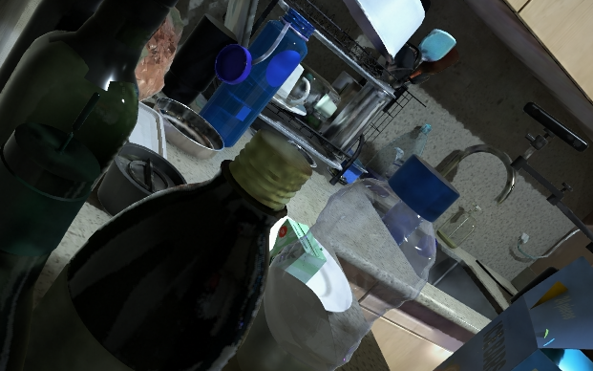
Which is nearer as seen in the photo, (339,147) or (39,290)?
(39,290)

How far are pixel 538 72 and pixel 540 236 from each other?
2.546 feet

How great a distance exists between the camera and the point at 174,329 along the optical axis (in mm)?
215

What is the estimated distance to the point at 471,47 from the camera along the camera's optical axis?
59.72 inches

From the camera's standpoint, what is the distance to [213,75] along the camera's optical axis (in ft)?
3.217

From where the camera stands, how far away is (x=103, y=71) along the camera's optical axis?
0.247m

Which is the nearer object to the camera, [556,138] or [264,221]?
[264,221]

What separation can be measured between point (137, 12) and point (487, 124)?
1.605 metres

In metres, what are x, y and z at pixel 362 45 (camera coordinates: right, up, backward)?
(0.185, 0.395, -1.432)

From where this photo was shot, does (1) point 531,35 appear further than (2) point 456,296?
No

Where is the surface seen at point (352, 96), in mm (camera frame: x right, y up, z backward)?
(153, 244, -1384)

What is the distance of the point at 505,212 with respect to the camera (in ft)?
6.267

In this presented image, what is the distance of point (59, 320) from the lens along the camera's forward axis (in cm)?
22.6

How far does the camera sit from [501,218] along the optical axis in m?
1.921

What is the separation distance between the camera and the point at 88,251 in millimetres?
232

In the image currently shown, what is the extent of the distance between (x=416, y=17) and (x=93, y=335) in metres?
1.126

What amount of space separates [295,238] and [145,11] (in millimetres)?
361
